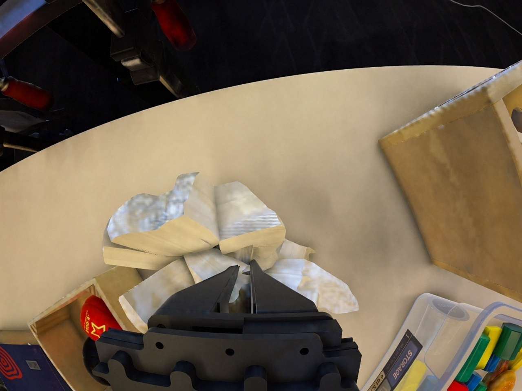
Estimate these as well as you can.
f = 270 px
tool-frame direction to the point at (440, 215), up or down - up
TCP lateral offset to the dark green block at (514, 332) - right 0.32 m
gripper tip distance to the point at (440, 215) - 0.16 m
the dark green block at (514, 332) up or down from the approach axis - down
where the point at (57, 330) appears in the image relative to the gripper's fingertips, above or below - below
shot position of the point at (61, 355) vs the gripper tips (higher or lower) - lower
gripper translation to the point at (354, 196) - right 0.09 m, up 0.05 m, forward 0.07 m
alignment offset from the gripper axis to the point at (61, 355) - left 0.20 m, down 0.13 m
